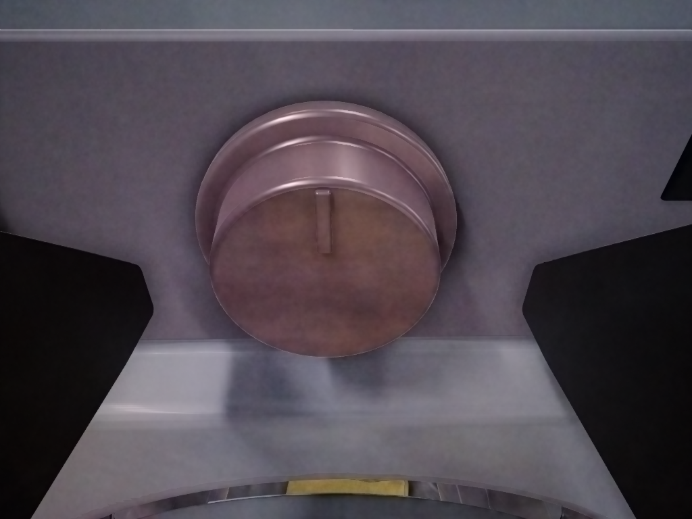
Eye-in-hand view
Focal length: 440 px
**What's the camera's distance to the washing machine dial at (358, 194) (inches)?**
2.5 inches

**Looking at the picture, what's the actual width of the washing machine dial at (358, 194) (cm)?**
4.3 centimetres

